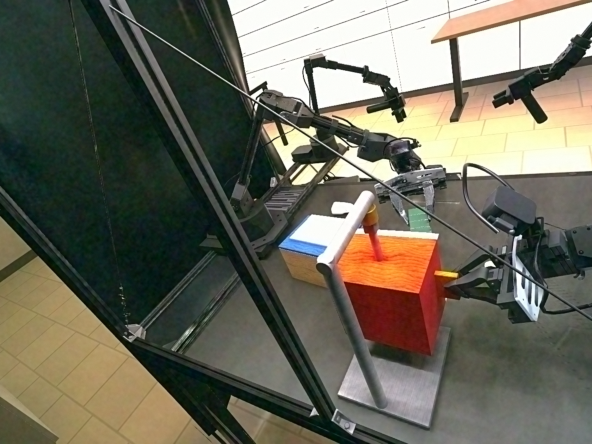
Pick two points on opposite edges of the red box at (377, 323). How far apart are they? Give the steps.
True size ≈ 29.0 cm
Endpoints: (359, 404), (399, 230)
Size in pixels = √((399 - 359)² + (404 - 230)²) = 179 px
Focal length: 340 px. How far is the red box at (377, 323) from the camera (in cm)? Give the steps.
Distance = focal length × true size / size in pixels = 340 × 29.0 / 179 = 55.1 cm
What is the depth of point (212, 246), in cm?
108.2
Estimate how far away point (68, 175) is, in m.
0.758
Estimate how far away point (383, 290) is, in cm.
47.6
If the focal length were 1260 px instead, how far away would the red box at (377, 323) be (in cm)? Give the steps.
Distance = focal length × true size / size in pixels = 1260 × 29.0 / 179 = 204.1 cm
